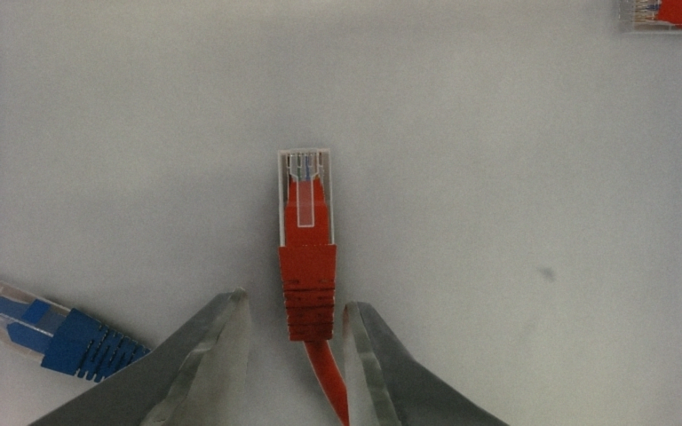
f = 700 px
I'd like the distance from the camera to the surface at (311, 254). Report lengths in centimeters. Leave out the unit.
15.4
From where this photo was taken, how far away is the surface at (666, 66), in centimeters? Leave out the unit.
16.3
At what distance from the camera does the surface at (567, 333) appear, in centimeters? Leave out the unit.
17.4
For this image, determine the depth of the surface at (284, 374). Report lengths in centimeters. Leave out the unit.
17.4
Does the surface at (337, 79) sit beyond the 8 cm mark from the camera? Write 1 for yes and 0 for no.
1
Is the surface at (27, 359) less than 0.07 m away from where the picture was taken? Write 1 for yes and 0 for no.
0
